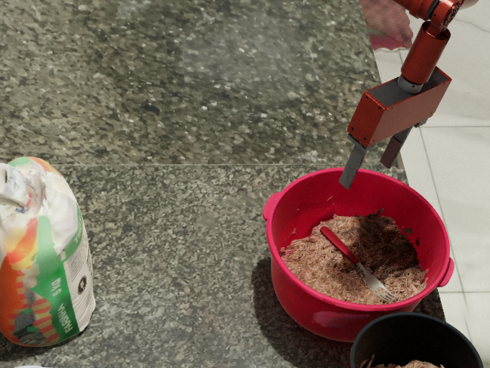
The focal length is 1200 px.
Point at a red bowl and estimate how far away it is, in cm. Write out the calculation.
Location: (288, 205)
Edges: (274, 287), (431, 205)
Size in the image = √((431 - 274)² + (287 - 205)²) = 177 px
True size ≈ 29.6 cm
Depth = focal length × true size / size in the image = 1200 × 29.6 / 177 = 200.7 cm
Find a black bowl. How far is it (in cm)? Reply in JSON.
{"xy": [433, 347], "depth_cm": 185.5}
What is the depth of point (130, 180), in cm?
216.0
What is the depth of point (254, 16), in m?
2.455
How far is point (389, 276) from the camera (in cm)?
197.2
